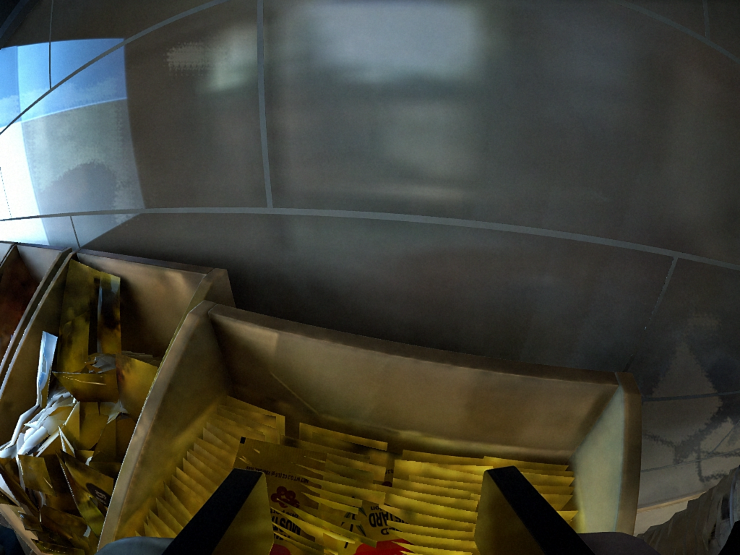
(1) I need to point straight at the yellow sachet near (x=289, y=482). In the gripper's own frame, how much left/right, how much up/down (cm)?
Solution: left 2.9 centimetres, down 1.9 centimetres
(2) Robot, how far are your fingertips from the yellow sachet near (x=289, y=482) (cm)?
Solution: 5.1 centimetres
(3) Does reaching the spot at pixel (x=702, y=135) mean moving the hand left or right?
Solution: right
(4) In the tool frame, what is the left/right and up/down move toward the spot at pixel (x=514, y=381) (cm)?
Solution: right 4.3 centimetres, up 2.1 centimetres
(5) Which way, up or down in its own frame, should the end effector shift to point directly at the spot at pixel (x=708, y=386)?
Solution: down
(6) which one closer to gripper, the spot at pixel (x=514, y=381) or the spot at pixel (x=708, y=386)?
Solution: the spot at pixel (x=514, y=381)
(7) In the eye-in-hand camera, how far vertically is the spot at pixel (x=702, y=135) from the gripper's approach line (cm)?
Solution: up 11.5 centimetres
